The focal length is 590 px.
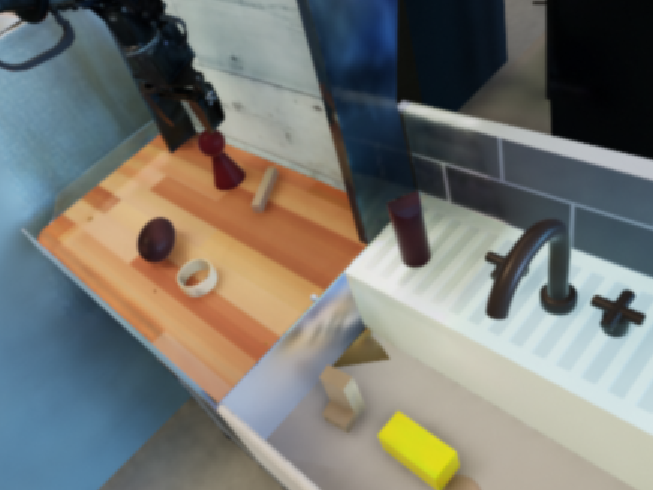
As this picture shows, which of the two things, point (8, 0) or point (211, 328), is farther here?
point (211, 328)

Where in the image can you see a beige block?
(345,411)

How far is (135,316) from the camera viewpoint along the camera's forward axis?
57.8 centimetres

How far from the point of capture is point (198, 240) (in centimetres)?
63.1

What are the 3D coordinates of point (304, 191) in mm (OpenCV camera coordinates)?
(-24, -58, 640)

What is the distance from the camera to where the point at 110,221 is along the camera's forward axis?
0.699 metres

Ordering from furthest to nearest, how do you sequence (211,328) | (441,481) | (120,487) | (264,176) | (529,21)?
(529,21), (120,487), (264,176), (211,328), (441,481)

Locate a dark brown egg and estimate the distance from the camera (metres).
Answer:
[158,250], 0.597 metres

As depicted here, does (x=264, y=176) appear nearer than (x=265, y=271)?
No

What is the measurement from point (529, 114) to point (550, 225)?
1159 millimetres

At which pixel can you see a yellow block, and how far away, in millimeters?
(411, 438), 493 millimeters

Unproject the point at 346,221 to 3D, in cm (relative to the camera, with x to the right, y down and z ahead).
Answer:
(1.9, -2.4, 59.2)

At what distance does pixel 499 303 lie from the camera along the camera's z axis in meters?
0.376

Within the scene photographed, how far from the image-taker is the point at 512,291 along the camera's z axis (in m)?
0.374

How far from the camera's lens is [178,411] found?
3.730 ft

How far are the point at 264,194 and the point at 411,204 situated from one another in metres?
0.206

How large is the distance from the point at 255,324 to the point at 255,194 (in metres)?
0.182

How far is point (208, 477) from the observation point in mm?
1028

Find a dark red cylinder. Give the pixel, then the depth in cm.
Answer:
(417, 239), 50.2 cm

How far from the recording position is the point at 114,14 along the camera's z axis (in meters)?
0.505

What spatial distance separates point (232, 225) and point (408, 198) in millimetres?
224
